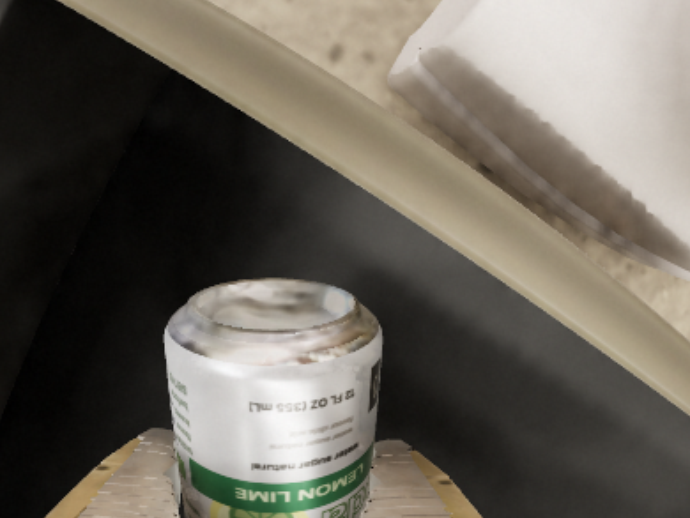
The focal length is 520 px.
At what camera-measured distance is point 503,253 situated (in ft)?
0.303

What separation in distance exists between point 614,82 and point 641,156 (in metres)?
0.051

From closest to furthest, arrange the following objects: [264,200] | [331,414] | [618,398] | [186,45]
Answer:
[186,45]
[331,414]
[264,200]
[618,398]

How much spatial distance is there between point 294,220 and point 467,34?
6.84 inches

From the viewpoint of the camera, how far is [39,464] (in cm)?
26.5

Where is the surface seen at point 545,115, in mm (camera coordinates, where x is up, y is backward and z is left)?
(92, -316, -134)

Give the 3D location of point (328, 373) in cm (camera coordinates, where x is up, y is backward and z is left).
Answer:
(-2.8, -12.5, 0.4)

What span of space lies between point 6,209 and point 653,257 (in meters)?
0.500

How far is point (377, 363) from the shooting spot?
0.142 metres

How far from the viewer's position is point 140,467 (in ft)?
0.410

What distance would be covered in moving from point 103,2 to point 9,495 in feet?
1.106

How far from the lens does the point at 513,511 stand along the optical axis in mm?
282

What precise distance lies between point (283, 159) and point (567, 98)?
7.51 inches

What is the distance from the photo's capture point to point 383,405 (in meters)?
0.259

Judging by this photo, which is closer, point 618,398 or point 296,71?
point 296,71

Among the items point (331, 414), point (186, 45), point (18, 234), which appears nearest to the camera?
point (186, 45)

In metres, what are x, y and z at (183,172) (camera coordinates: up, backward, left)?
(0.040, -0.227, 0.074)

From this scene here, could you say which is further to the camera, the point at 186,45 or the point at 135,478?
the point at 135,478

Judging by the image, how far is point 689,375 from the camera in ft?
0.333

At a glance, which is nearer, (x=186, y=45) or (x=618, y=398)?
(x=186, y=45)

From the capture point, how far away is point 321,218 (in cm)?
23.5

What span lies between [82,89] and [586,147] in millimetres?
300

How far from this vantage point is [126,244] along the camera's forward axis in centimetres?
23.4
